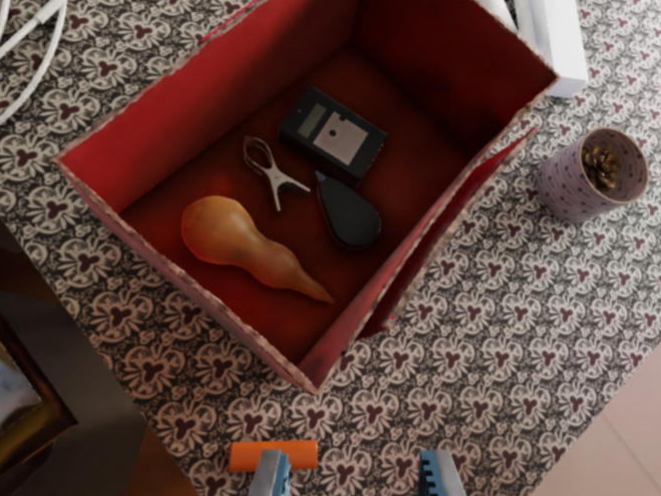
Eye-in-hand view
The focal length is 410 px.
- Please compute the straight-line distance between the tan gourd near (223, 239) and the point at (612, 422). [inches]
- 54.1 inches
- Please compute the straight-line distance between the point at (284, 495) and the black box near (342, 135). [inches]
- 11.9 inches
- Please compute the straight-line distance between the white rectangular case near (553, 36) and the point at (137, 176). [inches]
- 17.2 inches
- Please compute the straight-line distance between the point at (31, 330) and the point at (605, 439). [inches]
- 61.0 inches
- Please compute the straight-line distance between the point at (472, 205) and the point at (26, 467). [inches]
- 36.1 inches
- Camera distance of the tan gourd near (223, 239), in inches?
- 11.8 inches
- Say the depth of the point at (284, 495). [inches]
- 4.6 inches
